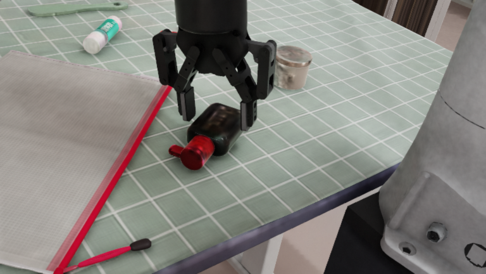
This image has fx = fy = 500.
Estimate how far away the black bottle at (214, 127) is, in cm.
60.2
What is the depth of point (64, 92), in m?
0.633
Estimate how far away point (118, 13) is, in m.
0.870
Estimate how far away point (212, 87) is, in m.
0.705
